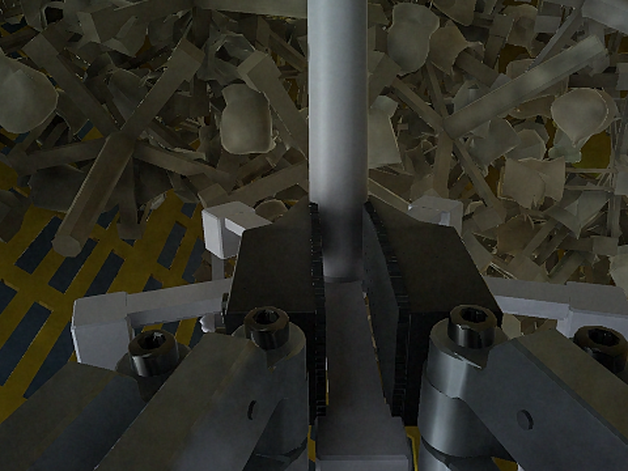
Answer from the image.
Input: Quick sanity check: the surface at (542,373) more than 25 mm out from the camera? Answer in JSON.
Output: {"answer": true}
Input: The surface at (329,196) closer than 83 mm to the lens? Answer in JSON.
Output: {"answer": false}
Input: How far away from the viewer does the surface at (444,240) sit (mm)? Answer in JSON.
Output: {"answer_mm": 93}
